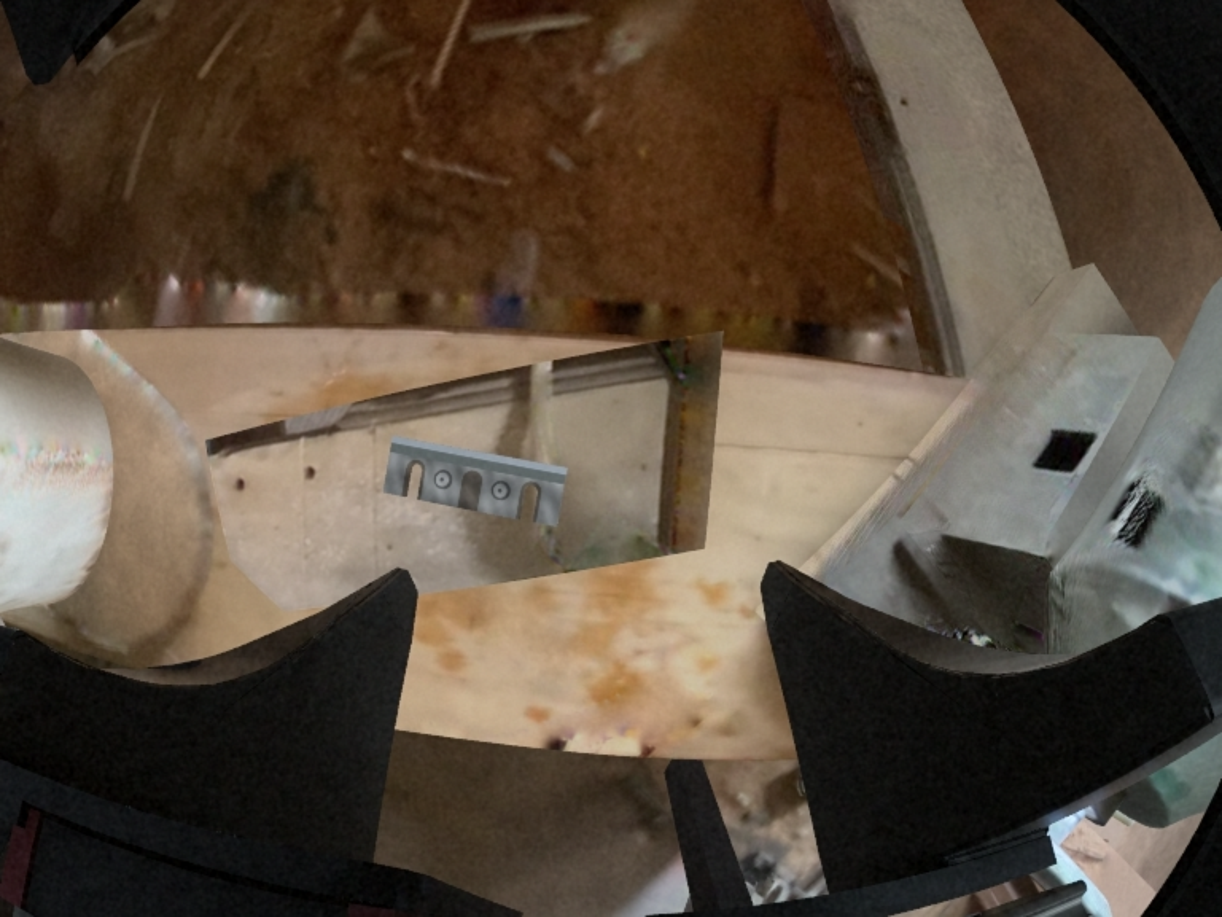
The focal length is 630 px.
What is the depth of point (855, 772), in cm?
9.4
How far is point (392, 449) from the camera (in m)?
0.28
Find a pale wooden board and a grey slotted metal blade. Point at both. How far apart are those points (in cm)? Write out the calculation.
Pale wooden board: at (272, 483), depth ≈ 28.9 cm
Grey slotted metal blade: at (457, 476), depth ≈ 28.5 cm
Offset in the image plane ≈ 10.2 cm
Depth offset = 28.9 - 28.5 = 0.4 cm
Distance = sqrt(offset in the image plane^2 + depth offset^2) = sqrt(10.2^2 + 0.4^2) = 10.2 cm
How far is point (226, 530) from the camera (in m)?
0.29
